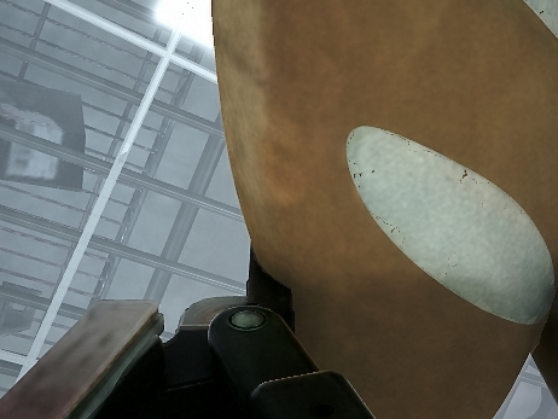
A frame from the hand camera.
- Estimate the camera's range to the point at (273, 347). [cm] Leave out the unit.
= 11.8
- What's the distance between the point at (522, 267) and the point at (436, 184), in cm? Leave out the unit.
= 2.3
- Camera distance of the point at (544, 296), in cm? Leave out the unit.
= 14.2
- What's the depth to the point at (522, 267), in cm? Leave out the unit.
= 13.5
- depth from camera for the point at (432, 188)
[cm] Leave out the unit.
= 12.6
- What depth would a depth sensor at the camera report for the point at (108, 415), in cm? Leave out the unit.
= 10.8
